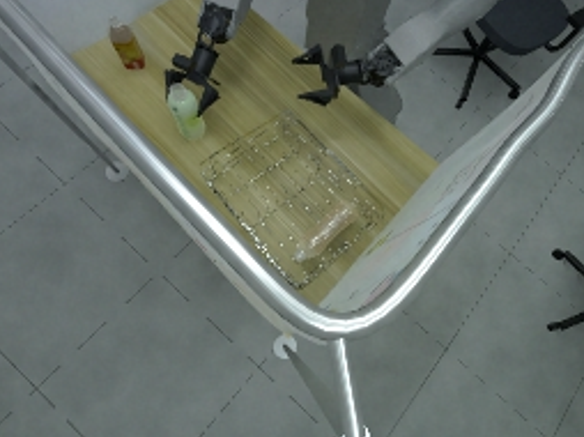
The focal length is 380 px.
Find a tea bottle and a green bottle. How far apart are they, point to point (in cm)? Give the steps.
Tea bottle: at (123, 35), depth ≈ 99.5 cm
Green bottle: at (182, 102), depth ≈ 92.7 cm
Gap across the image ≈ 26.7 cm
Depth gap = 99.5 − 92.7 = 6.8 cm
Straight-line distance = √(gap across the image² + depth gap²) = √(26.7² + 6.8²) = 27.6 cm
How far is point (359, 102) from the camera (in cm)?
120.7
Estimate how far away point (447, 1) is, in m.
0.895
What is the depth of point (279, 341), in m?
1.640
